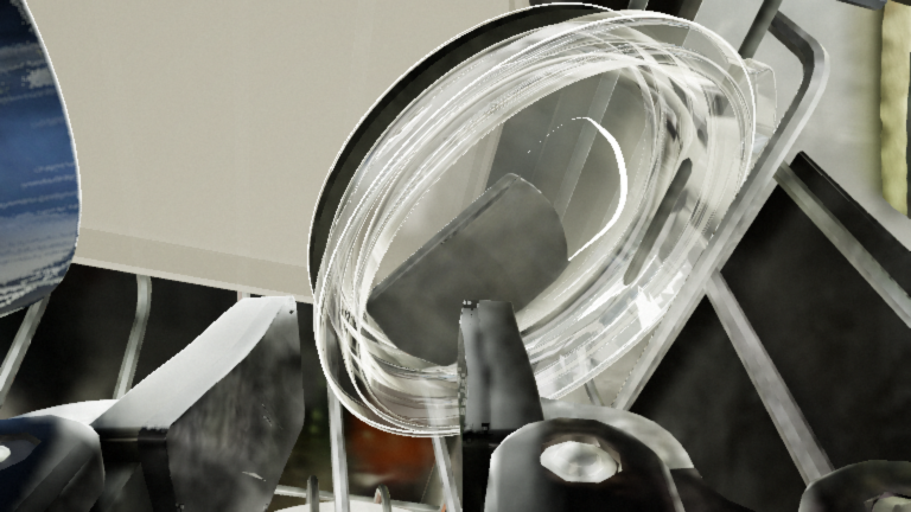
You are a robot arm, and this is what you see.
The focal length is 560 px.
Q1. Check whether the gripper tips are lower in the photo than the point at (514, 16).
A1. Yes.

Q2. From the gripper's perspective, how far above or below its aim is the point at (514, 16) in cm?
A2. Up by 5.0 cm.

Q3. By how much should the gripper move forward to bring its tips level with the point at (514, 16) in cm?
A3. About 1.0 cm.

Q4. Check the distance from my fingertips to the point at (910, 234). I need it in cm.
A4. About 21.3 cm.

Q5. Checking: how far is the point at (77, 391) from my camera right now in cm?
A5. About 24.0 cm.

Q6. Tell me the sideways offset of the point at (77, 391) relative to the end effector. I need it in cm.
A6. Left by 15.1 cm.

